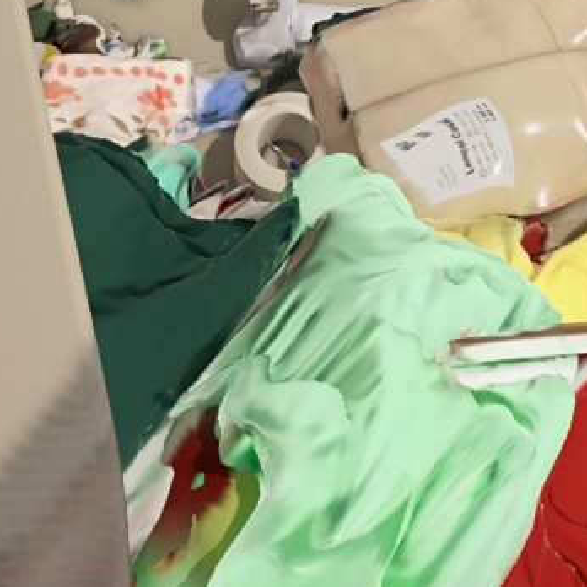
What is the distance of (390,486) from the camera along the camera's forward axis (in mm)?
429

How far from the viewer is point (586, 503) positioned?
0.550 meters

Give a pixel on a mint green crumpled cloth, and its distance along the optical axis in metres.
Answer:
(370, 430), 0.436 metres

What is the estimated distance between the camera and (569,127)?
69.2cm

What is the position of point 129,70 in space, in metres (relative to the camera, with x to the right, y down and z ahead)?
(-0.212, -0.290, 0.784)

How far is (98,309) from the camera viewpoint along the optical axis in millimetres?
567

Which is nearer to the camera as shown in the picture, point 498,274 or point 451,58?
point 498,274

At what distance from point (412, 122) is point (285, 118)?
0.569 feet

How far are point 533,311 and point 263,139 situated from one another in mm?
458

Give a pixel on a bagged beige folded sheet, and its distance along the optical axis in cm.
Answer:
(495, 132), 69.0 cm

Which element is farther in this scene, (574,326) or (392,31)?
(392,31)

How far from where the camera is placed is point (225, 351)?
503mm

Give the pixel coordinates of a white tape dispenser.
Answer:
(270,31)

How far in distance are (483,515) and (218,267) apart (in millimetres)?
267

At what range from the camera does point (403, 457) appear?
44.3 centimetres

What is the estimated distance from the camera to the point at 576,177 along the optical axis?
0.699 metres

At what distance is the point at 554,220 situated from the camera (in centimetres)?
72.0

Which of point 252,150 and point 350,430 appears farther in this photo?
point 252,150

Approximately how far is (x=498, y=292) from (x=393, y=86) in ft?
1.101

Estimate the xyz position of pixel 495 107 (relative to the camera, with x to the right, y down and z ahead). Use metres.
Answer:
(0.207, -0.199, 0.696)
